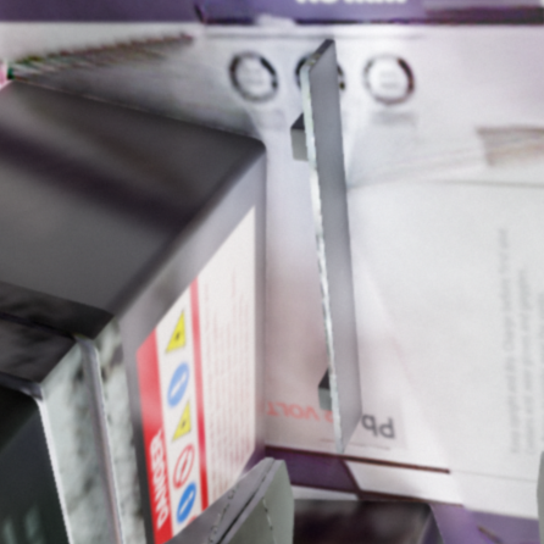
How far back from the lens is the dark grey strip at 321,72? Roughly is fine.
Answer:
9 inches.
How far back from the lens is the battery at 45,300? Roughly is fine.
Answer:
8 inches.
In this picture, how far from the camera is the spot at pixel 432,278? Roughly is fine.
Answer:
10 inches.
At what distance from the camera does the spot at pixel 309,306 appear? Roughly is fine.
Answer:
11 inches.
